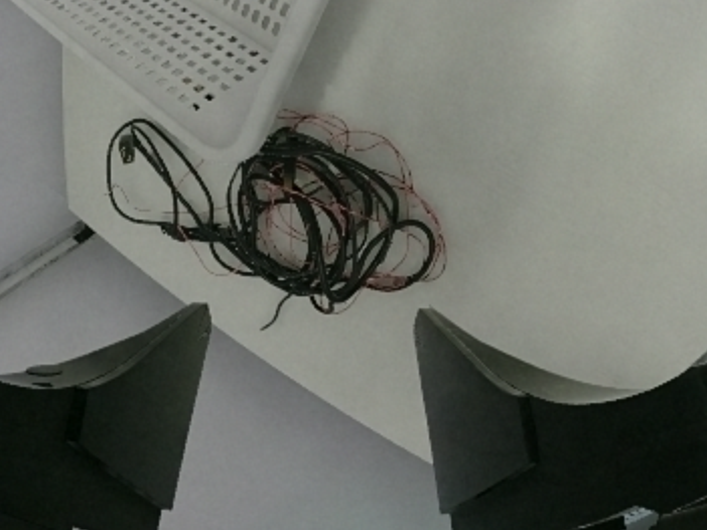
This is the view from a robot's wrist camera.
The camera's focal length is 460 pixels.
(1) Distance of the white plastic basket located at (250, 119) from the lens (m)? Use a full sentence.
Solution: The picture puts the white plastic basket located at (250, 119) at a depth of 0.224 meters.
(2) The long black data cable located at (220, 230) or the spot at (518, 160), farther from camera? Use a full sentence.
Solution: In this photo, of the long black data cable located at (220, 230) and the spot at (518, 160), the more distant one is the long black data cable located at (220, 230).
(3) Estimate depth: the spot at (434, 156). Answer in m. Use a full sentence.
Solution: From the lens, the spot at (434, 156) is about 0.309 meters away.
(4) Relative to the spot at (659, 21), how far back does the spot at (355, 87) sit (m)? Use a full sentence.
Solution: From the viewpoint, the spot at (355, 87) is farther than the spot at (659, 21) by approximately 0.107 meters.
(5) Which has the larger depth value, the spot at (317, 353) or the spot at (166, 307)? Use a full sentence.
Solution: Of the spot at (317, 353) and the spot at (166, 307), the one sitting further away is the spot at (166, 307).
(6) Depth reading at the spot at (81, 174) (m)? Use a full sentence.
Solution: Measured from the camera, the spot at (81, 174) is 0.513 meters away.
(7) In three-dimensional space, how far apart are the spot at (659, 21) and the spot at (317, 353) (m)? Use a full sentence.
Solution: The Euclidean distance from the spot at (659, 21) to the spot at (317, 353) measures 0.429 meters.
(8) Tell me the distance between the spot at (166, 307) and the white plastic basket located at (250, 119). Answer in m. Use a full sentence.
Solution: The spot at (166, 307) and the white plastic basket located at (250, 119) are 0.463 meters apart.
